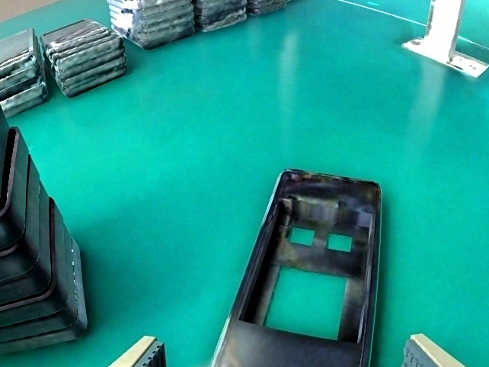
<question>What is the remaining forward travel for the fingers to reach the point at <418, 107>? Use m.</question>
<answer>0.144 m</answer>
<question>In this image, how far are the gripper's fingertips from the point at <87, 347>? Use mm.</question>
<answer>84 mm</answer>
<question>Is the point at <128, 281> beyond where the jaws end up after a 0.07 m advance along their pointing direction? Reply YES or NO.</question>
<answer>NO</answer>
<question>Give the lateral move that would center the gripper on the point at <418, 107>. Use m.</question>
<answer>right: 0.113 m</answer>
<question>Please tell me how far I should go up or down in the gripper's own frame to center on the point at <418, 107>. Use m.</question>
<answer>up: 0.122 m</answer>
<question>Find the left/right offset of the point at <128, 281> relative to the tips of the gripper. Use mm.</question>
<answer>left: 71 mm</answer>
